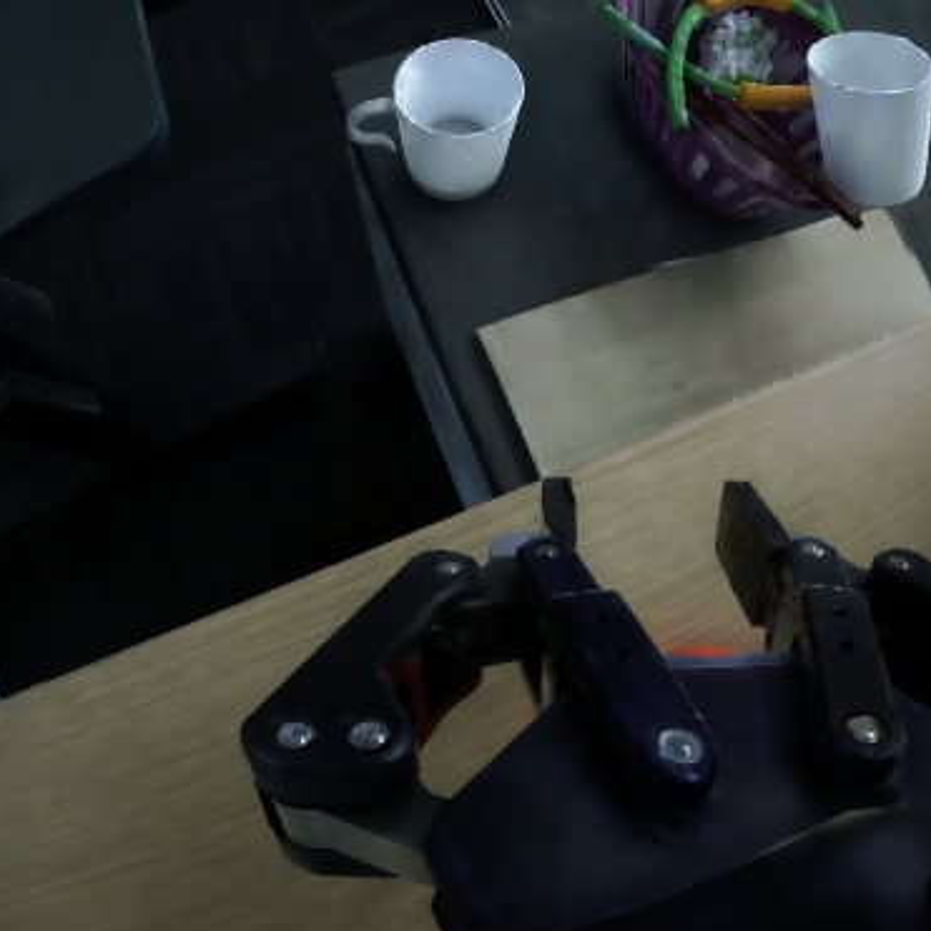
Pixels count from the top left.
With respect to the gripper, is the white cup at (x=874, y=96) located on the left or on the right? Easy: right.
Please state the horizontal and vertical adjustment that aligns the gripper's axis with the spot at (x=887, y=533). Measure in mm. The gripper should go 116mm to the right and 37mm down.
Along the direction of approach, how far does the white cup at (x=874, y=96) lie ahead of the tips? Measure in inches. The white cup at (x=874, y=96) is 6.3in ahead.
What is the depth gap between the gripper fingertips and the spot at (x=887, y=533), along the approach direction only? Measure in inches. Still 2.3in.
